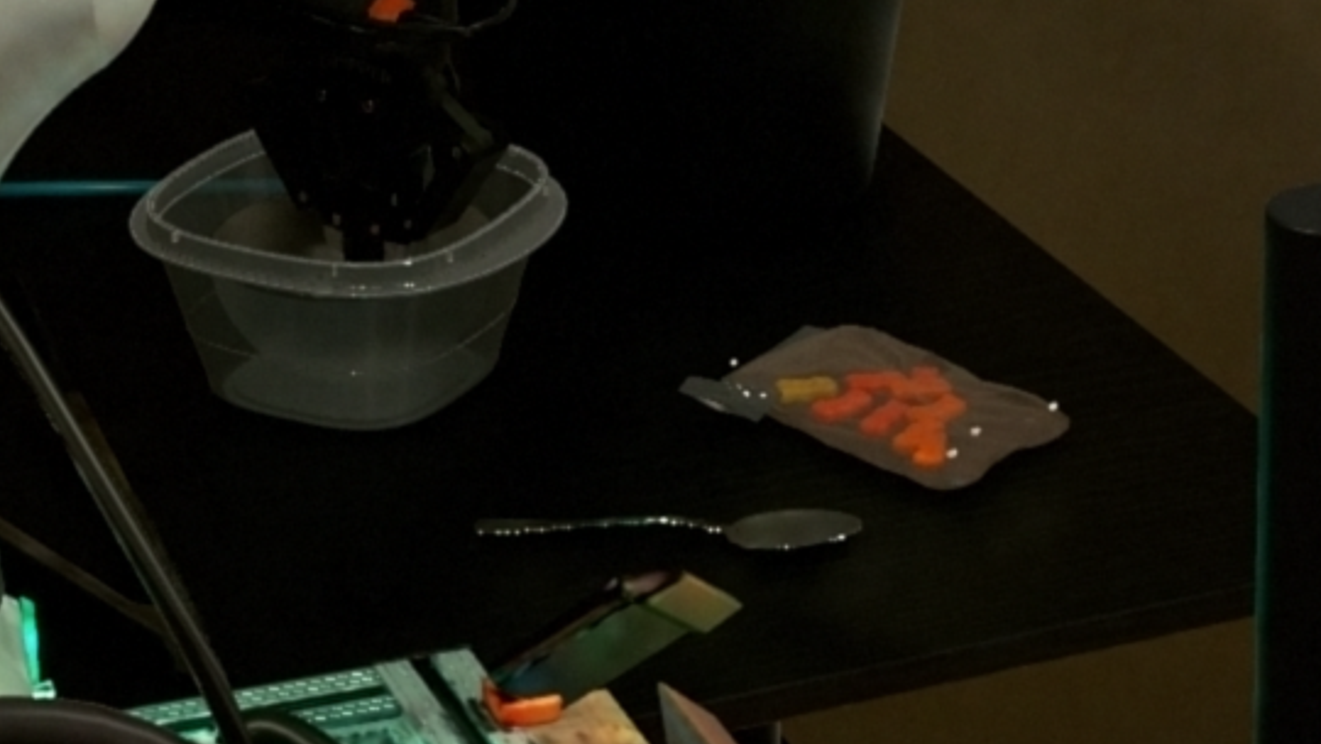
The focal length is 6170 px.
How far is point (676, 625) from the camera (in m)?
2.13
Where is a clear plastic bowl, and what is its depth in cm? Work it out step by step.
Location: (319, 338)
Edges: (166, 272), (518, 292)
Size in the image = √((518 − 166)² + (292 − 272)²) = 353 px
Physical size ≈ 14.9 cm
Depth = focal length × physical size ÷ size in the image = 6170 × 14.9 ÷ 353 = 260.4 cm
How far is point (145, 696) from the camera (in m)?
2.35
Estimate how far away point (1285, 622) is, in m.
1.67
